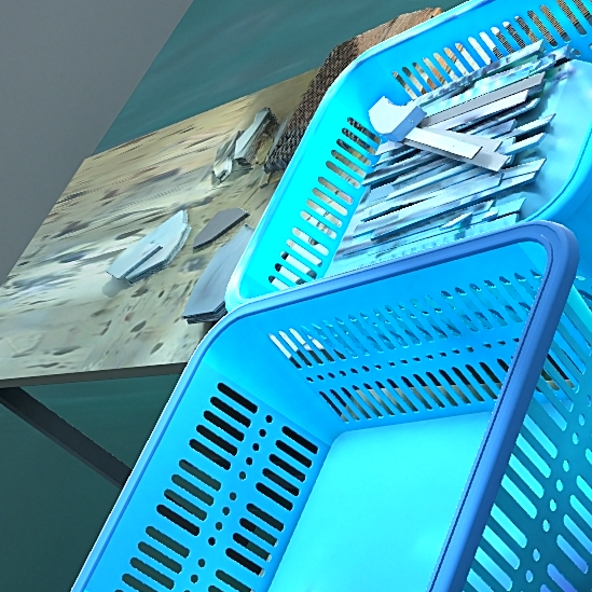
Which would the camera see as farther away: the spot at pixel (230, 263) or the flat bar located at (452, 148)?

The spot at pixel (230, 263)

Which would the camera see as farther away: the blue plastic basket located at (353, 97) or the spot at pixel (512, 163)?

The blue plastic basket located at (353, 97)

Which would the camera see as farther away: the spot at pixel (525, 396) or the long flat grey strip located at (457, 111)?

The long flat grey strip located at (457, 111)

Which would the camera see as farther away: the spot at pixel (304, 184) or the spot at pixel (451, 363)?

The spot at pixel (304, 184)

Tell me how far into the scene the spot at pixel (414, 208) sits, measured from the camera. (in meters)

Approx. 1.43m

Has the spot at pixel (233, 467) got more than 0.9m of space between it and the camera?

Yes

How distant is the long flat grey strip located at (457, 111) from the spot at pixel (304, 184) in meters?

Approx. 0.20m

